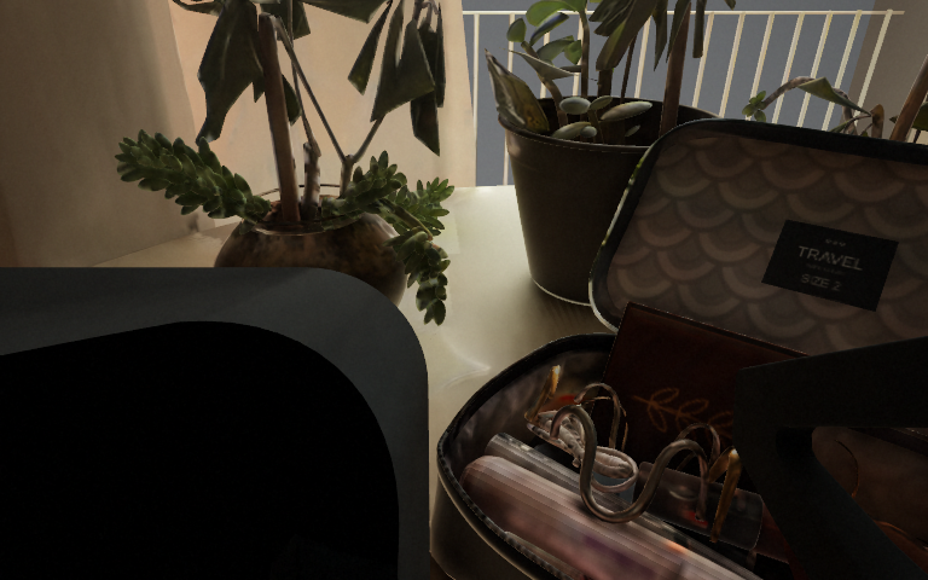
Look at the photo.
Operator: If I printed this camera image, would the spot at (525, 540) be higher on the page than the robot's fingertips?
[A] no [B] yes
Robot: [A]
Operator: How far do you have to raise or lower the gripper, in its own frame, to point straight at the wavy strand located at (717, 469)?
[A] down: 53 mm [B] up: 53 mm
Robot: [A]
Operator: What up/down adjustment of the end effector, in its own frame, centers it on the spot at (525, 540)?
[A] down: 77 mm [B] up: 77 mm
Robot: [A]
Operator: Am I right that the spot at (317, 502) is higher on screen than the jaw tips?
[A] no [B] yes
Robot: [A]
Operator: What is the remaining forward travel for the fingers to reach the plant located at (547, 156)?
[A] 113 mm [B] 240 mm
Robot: [B]
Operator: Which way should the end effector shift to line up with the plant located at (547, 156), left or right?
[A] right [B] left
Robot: [A]
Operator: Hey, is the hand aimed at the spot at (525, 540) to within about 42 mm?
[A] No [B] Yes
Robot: [A]
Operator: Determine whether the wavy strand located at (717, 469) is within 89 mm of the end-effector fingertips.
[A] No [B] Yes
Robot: [A]
